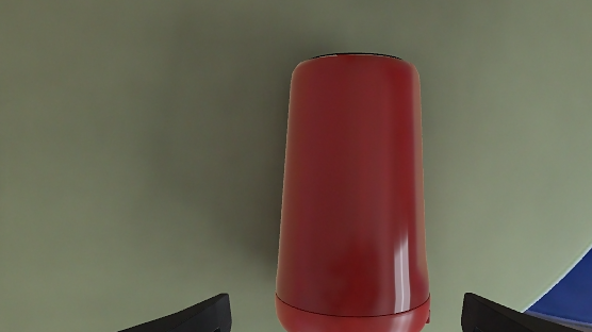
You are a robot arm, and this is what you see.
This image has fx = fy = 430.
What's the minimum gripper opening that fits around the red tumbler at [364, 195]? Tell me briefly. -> Measured across, the red tumbler at [364, 195] comes to 7.1 centimeters.
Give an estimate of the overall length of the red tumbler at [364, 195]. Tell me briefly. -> The longest measurement of the red tumbler at [364, 195] is around 12.1 centimeters.
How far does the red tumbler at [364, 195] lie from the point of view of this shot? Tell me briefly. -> Looking through the camera, the red tumbler at [364, 195] is about 19.9 centimeters away.
